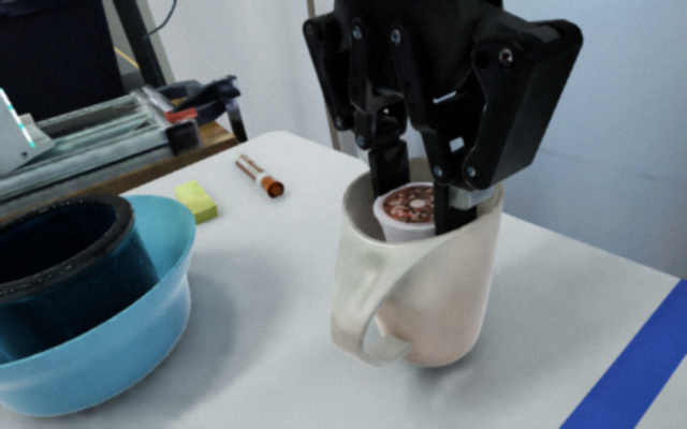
Q: Where along the depth axis is the white mug @ (440,284), counting from the camera?
A: About 21.7 cm
Q: Is the marker @ (253,167) or the light blue bowl @ (44,390) the nearer one?
A: The light blue bowl
Q: Which is at less depth: point (471,181) or point (143,257)?
A: Point (471,181)
Q: Could you tell me how far apart the white mug @ (440,284) and the marker @ (253,167) really are?
A: About 33.1 cm
Q: If you stretched a string from the light blue bowl @ (44,390) straight to point (471,181), how long would it be?
A: About 25.8 cm
Q: Say how far point (143,257) is from point (303,373).
A: About 12.5 cm
Q: Which is the more distant of point (303,373) and point (233,308)?
A: Point (233,308)
Q: For this image, determine the depth of point (118,419).
A: About 27.0 cm
